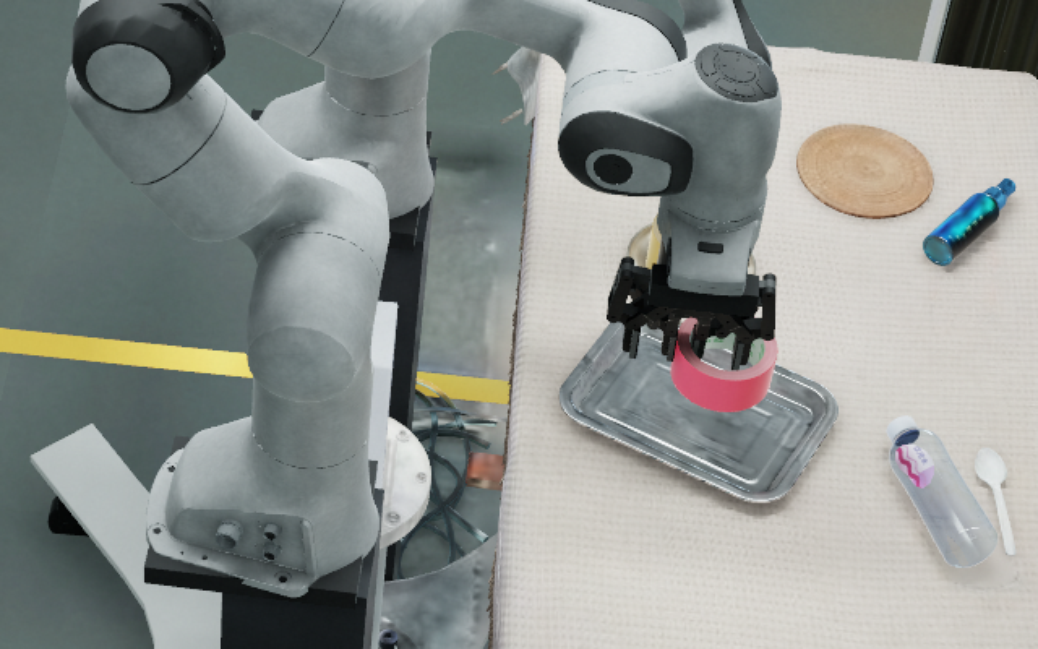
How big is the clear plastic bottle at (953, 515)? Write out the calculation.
Real span ≈ 15.7 cm
Edges: (902, 431), (981, 562)
Span in pixels = sqrt((981 - 902)^2 + (562 - 431)^2) = 153 px
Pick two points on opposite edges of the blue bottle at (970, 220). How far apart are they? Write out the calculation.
Real span ≈ 10.6 cm
Edges: (927, 259), (994, 199)
Span in pixels = sqrt((994 - 927)^2 + (259 - 199)^2) = 90 px
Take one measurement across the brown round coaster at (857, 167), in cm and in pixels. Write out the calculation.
Real span ≈ 15.7 cm
Edges: (799, 150), (930, 193)
Span in pixels = sqrt((930 - 799)^2 + (193 - 150)^2) = 138 px
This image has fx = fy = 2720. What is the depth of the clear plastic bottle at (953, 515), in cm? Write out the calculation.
Distance from the camera = focal length * real span / span in pixels = 2720 * 15.7 / 153 = 279.1 cm
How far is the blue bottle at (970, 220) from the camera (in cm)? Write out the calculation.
Distance from the camera = focal length * real span / span in pixels = 2720 * 10.6 / 90 = 320.4 cm
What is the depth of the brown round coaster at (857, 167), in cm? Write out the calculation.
Distance from the camera = focal length * real span / span in pixels = 2720 * 15.7 / 138 = 309.4 cm
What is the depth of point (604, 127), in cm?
218.8
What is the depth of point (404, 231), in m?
2.931
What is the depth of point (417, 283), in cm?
300.1
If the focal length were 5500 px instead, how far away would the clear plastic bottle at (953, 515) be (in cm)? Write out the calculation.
Distance from the camera = focal length * real span / span in pixels = 5500 * 15.7 / 153 = 564.4 cm
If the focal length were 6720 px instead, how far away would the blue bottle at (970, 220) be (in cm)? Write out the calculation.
Distance from the camera = focal length * real span / span in pixels = 6720 * 10.6 / 90 = 791.5 cm
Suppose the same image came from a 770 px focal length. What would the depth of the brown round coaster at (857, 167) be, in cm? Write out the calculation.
Distance from the camera = focal length * real span / span in pixels = 770 * 15.7 / 138 = 87.6 cm
